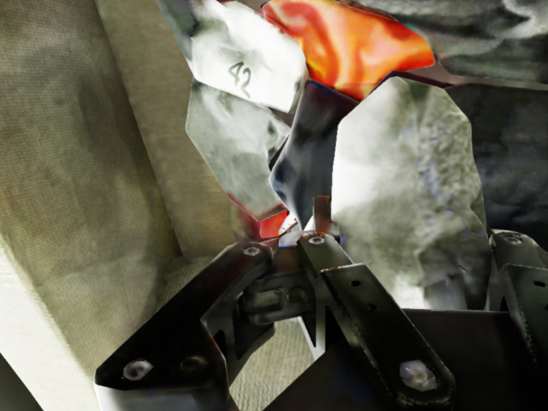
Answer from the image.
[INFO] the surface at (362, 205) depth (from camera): 5 in
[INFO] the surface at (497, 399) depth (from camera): 3 in
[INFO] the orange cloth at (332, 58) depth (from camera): 14 in
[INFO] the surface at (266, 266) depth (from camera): 4 in
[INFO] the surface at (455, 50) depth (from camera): 13 in
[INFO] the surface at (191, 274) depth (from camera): 25 in
